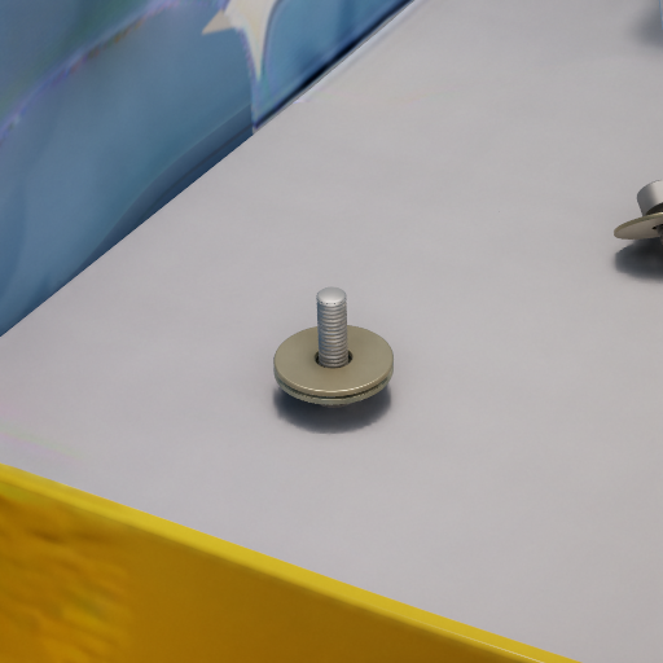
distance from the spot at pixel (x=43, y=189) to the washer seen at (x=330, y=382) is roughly 4 inches
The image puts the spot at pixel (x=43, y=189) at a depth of 27 inches.
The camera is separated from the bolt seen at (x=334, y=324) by 25 inches.
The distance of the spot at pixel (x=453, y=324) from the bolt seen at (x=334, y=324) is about 2 inches.
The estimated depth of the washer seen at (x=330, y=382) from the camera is 25 inches.
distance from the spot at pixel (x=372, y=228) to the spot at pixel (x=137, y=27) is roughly 4 inches
